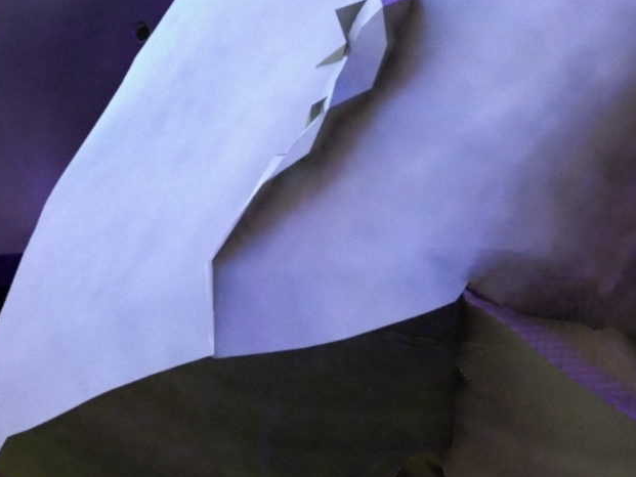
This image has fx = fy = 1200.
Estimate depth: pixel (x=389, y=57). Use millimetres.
around 101 mm

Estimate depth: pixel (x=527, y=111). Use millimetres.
around 94 mm

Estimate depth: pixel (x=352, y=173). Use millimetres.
around 98 mm

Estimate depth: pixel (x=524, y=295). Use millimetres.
around 93 mm

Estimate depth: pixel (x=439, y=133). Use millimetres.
around 96 mm

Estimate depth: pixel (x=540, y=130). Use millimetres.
around 93 mm

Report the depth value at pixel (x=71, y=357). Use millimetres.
around 104 mm

